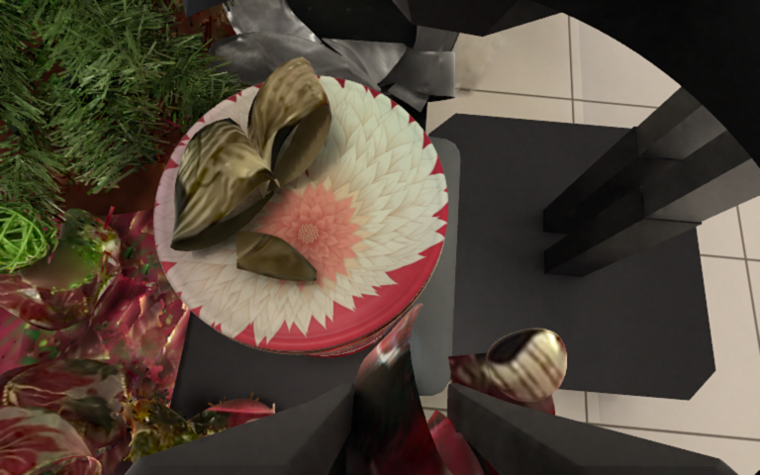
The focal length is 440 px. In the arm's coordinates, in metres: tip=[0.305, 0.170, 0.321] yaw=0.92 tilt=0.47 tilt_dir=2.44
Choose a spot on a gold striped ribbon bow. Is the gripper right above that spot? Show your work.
Gold striped ribbon bow: at (289, 99)
Going straight down, the gripper lands at: (379, 382)
Error right in the image ≈ -0.048 m
Error up in the image ≈ 0.134 m
Image right, in the arm's axes = (cos(yaw), sin(yaw)) = (cos(0.92), sin(0.92)) = (0.606, 0.796)
Image up, in the arm's axes = (-sin(yaw), cos(yaw)) = (-0.796, 0.606)
Move = error right * image right + error up * image up = -0.048 * (0.606, 0.796) + 0.134 * (-0.796, 0.606) = (-0.136, 0.043) m
New position = tip + move = (0.305, 0.170) + (-0.136, 0.043) = (0.169, 0.213) m
Distance to move = sqrt((-0.136)^2 + 0.043^2) = 0.143 m
Lined up (within 0.02 m)? 0.143 >= 0.02, so no
